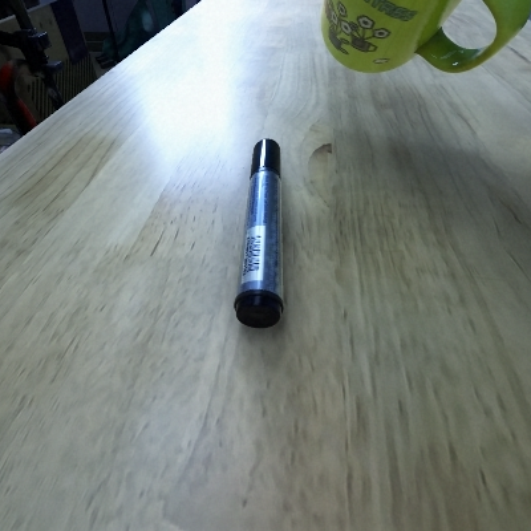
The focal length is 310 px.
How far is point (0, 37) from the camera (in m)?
0.387
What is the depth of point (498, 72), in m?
0.300
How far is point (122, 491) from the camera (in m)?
0.090
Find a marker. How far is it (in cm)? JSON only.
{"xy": [258, 302], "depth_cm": 11.0}
